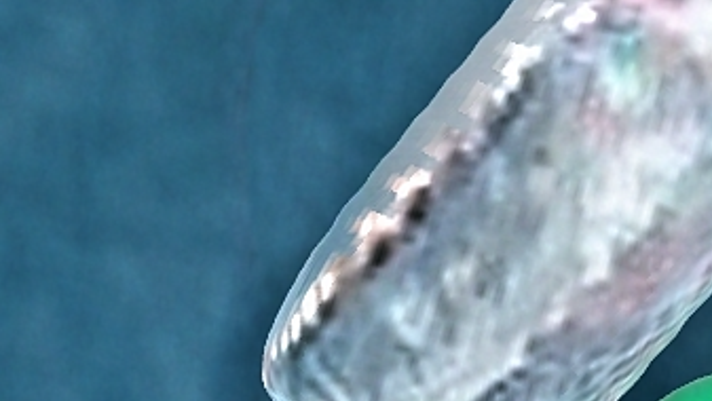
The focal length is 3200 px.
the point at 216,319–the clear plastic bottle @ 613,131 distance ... 11.1 centimetres
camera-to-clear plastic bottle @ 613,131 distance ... 63.5 centimetres
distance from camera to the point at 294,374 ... 64.0 centimetres
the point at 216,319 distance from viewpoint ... 69.8 centimetres
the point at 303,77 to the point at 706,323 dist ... 10.4 centimetres
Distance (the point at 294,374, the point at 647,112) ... 8.8 centimetres
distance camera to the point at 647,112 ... 63.5 centimetres
